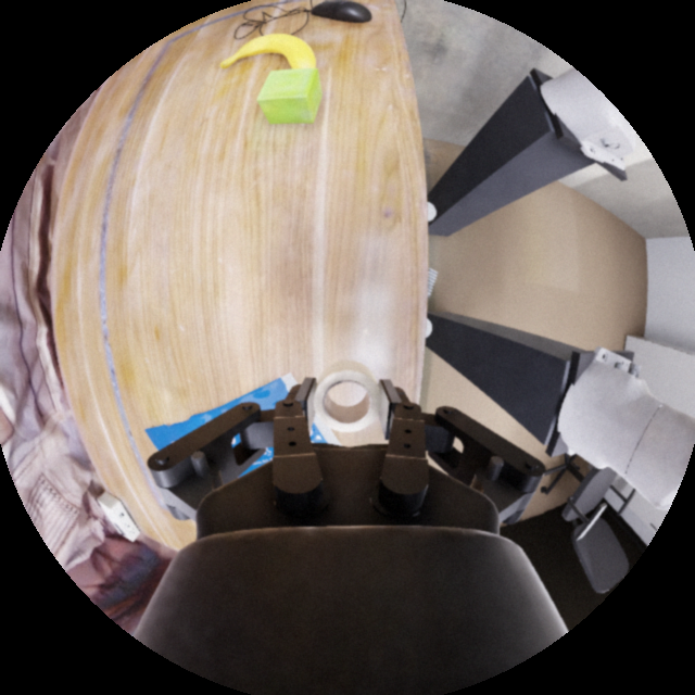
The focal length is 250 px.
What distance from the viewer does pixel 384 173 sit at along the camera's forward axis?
0.215m

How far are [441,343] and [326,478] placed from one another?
0.826 meters

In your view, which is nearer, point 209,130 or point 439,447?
point 439,447

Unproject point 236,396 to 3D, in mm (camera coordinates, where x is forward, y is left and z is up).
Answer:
(273, 133, -59)

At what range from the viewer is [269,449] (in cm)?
28.2

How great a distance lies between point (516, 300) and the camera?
107.1 centimetres

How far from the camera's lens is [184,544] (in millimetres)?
373

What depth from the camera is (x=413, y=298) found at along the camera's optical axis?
24.4cm

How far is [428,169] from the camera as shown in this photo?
946 millimetres

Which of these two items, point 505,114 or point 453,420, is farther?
point 505,114

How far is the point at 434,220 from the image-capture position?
2.638ft

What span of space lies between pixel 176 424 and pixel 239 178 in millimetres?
331

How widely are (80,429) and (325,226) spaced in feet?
2.252

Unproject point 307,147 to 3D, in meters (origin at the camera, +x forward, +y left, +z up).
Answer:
(0.209, 0.044, 0.221)

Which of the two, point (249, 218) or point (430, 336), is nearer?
point (249, 218)

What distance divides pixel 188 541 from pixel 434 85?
63.06 inches

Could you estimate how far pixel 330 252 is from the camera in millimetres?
236
